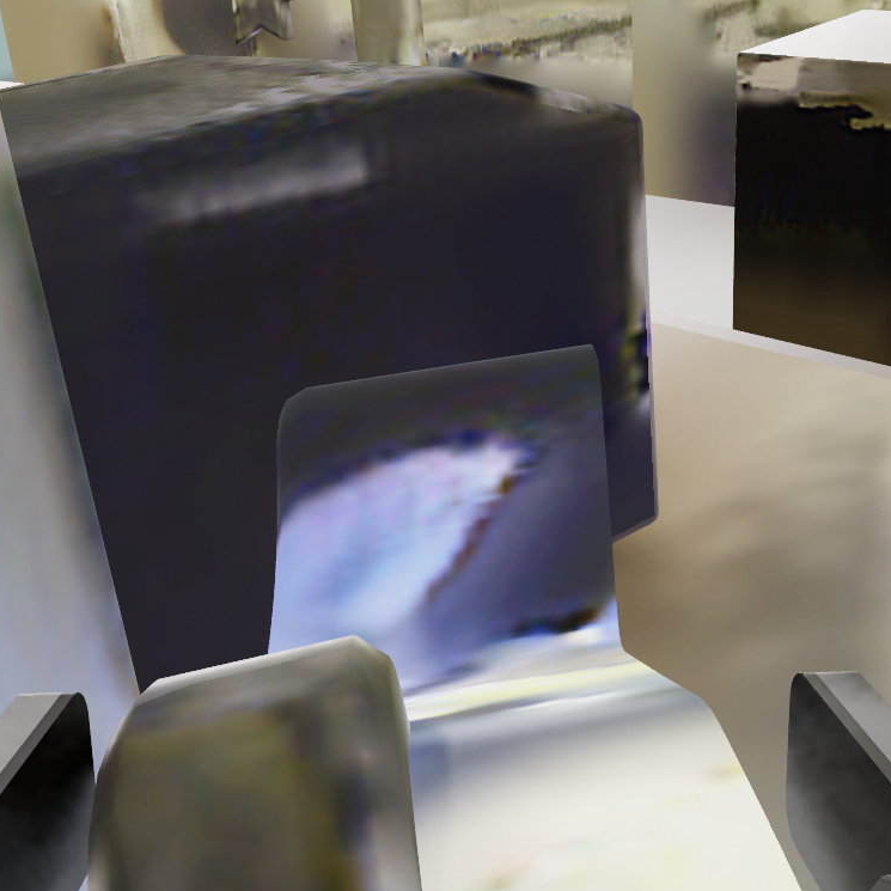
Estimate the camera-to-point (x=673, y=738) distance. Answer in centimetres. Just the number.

16.5

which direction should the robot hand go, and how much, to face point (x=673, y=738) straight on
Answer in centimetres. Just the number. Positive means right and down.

3.2, 0.6

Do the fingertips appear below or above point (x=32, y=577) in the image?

below

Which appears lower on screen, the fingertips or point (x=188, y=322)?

the fingertips

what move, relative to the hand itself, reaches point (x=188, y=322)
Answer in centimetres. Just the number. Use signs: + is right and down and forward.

-6.0, -3.9, 15.3

